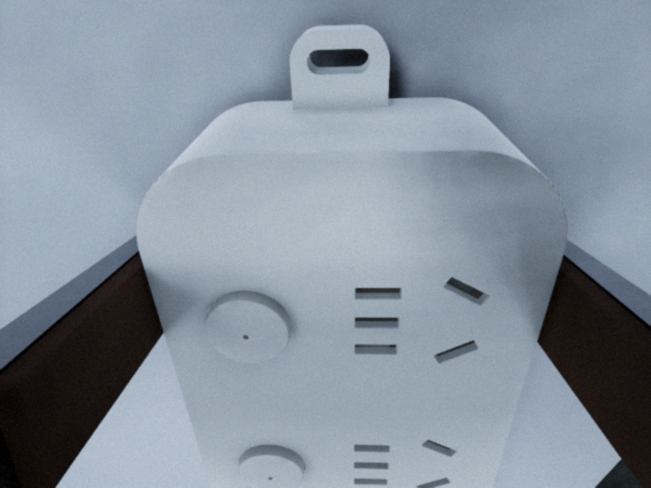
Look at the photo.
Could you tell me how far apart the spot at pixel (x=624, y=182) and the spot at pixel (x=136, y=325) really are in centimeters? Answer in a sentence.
I get 10.6 centimeters.

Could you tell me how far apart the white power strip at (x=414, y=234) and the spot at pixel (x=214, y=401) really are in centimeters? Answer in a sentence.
I get 5.4 centimeters.

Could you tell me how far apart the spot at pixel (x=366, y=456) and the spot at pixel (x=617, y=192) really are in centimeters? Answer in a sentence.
I get 8.3 centimeters.

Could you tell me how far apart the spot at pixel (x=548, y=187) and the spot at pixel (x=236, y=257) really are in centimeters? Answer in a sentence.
I get 4.7 centimeters.

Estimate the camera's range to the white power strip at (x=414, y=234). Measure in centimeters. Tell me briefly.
Approximately 6.6 centimeters.

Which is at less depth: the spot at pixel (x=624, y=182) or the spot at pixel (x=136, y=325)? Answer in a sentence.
It looks like the spot at pixel (x=136, y=325) is nearer.

